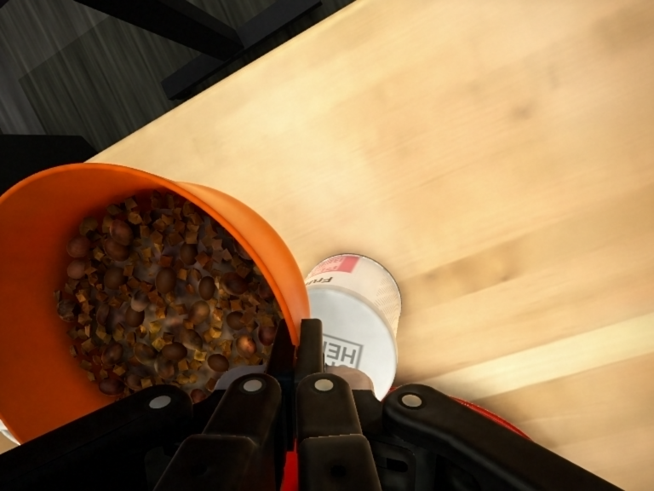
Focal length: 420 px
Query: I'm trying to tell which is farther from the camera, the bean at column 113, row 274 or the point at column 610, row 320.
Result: the point at column 610, row 320
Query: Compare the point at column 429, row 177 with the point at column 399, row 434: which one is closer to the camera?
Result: the point at column 399, row 434
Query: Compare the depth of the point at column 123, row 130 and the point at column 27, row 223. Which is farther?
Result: the point at column 123, row 130
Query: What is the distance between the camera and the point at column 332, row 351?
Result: 233mm
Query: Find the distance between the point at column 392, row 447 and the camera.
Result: 84mm
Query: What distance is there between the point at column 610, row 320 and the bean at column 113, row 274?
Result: 298mm
